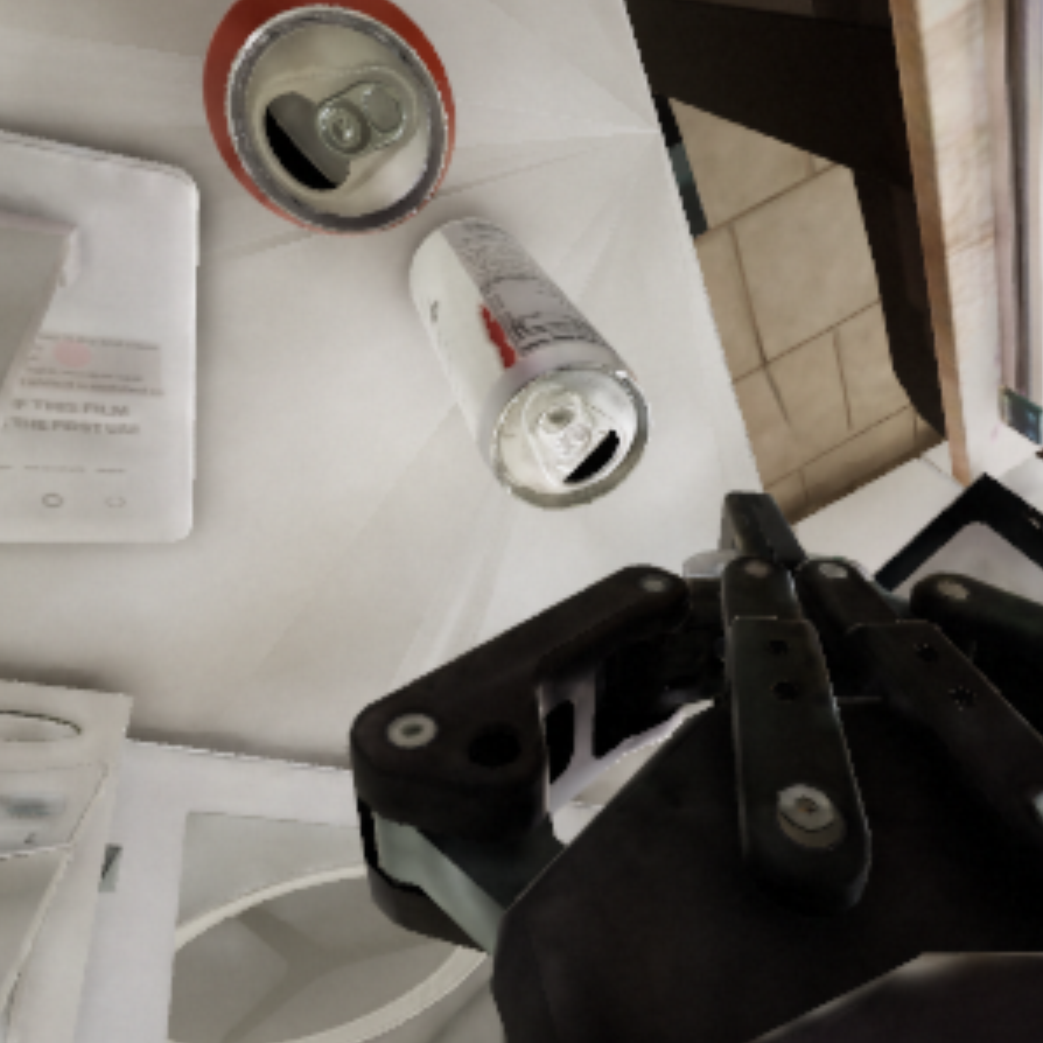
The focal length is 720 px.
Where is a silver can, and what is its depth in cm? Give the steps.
Position in the image: (509, 348)
Edge pixels: (455, 395), (594, 325)
Apparent size = √((594 − 455)² + (395 − 325)²) = 156 px
Physical size ≈ 5.3 cm
Distance from the camera = focal length × physical size ÷ apparent size = 720 × 5.3 ÷ 156 = 24.5 cm
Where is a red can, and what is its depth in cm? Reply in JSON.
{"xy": [365, 127], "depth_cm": 18.9}
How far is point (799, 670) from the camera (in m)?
0.091
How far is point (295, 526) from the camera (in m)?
0.388
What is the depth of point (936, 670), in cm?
9.2
